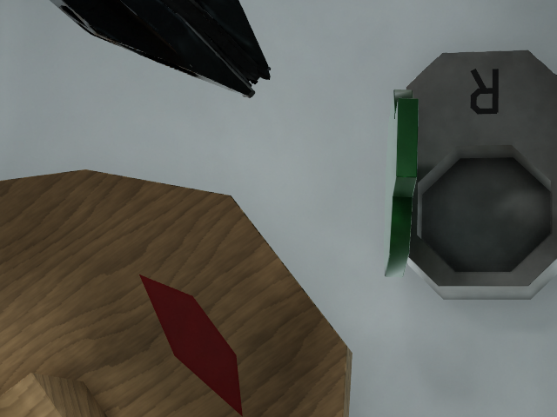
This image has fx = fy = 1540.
[INFO] the spot at <188, 325> depth value: 40 centimetres
[INFO] the spot at <441, 178> depth from viewpoint: 44 centimetres
[INFO] 3D dist the spot at <83, 400> to the spot at <441, 178>: 12 centimetres
[INFO] the spot at <506, 111> ↔ the spot at <251, 326> distance: 9 centimetres
[INFO] the spot at <467, 292> observed depth: 42 centimetres
[INFO] range to the spot at <83, 400>: 39 centimetres
